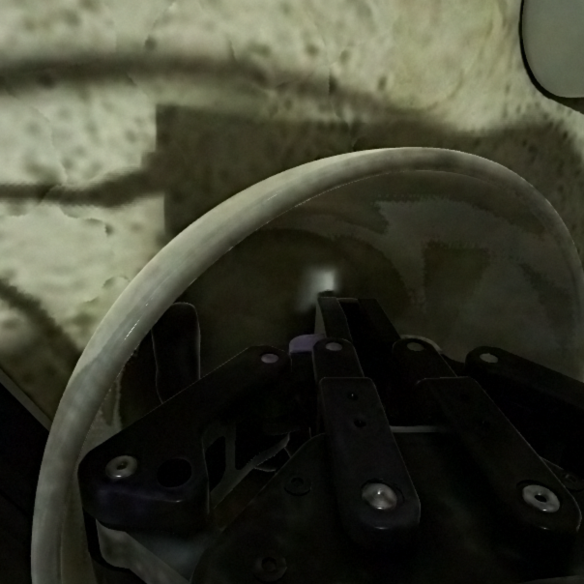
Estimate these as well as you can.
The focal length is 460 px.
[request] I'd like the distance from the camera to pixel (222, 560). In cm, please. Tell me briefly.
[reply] The distance from the camera to pixel (222, 560) is 7.0 cm.
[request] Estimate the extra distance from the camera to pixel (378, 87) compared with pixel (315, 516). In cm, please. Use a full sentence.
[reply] Subtracting the depth of pixel (315, 516) from that of pixel (378, 87) gives 9.5 cm.
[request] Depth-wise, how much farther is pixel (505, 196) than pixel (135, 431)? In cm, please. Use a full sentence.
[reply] The distance from the camera to pixel (505, 196) minus the distance to pixel (135, 431) comes out to 2.0 cm.
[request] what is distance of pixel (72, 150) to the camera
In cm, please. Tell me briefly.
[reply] Looking through the camera, pixel (72, 150) is about 13.1 cm away.
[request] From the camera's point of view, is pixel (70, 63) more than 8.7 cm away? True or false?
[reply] True
